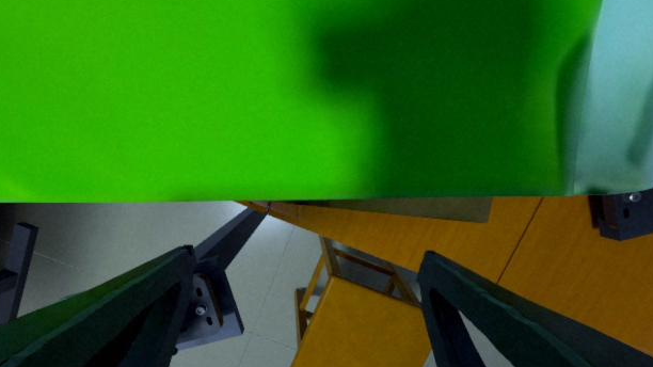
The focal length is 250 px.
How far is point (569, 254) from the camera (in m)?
0.297
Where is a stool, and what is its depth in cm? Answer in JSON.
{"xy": [335, 353], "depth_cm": 65.3}
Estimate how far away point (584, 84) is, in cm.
7.7
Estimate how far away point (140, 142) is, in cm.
7.7
